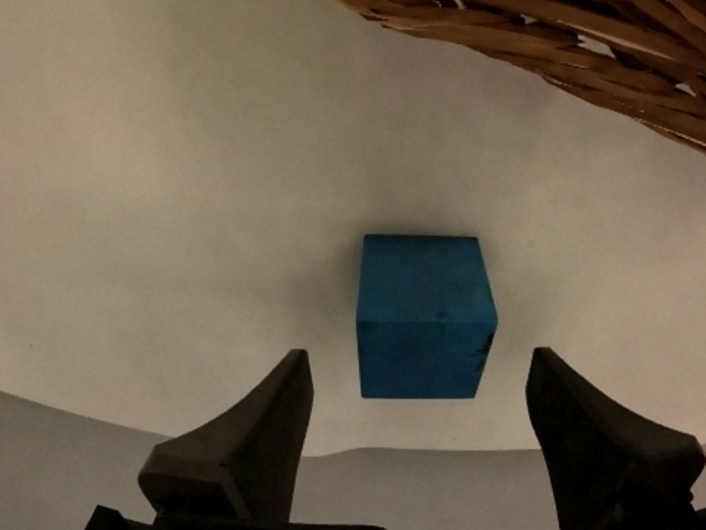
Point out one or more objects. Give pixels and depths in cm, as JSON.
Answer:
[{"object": "blue cube", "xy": [431, 298], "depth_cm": 14.3}]

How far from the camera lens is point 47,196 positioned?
17.2 cm

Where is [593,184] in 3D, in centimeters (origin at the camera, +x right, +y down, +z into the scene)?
(9.9, -3.5, 14.8)

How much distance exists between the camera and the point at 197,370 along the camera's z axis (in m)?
0.253

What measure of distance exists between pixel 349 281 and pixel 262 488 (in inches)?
4.58

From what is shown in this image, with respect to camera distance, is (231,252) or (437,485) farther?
(437,485)

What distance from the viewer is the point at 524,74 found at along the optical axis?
12.5cm

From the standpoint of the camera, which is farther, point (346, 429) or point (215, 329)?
point (346, 429)

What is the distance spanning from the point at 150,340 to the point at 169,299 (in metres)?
0.048

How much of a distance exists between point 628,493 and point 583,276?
0.437 ft

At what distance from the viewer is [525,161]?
14.6 cm

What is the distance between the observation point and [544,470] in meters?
0.315

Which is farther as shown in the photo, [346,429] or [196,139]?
[346,429]

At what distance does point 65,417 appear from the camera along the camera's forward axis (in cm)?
33.0

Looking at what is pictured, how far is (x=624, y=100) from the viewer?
0.048 m

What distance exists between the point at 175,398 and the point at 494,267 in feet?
0.803

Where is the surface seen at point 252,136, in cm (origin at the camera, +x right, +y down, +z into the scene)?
(-3.9, -4.9, 15.0)

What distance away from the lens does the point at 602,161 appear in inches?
5.54
